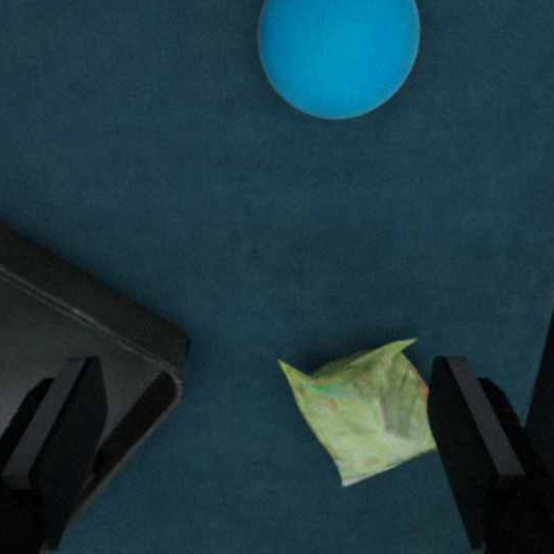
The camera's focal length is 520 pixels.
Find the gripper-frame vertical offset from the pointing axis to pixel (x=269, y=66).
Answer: up by 65 mm
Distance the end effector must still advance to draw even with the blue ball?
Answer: 82 mm
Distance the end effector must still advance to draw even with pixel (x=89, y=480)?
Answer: 127 mm
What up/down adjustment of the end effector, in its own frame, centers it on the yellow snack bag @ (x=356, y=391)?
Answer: down by 110 mm
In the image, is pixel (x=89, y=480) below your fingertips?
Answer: yes
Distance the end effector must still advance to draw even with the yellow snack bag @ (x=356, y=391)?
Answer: 110 mm
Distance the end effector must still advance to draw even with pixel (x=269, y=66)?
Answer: 99 mm
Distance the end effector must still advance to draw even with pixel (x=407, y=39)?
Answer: 91 mm
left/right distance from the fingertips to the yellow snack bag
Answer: right by 47 mm
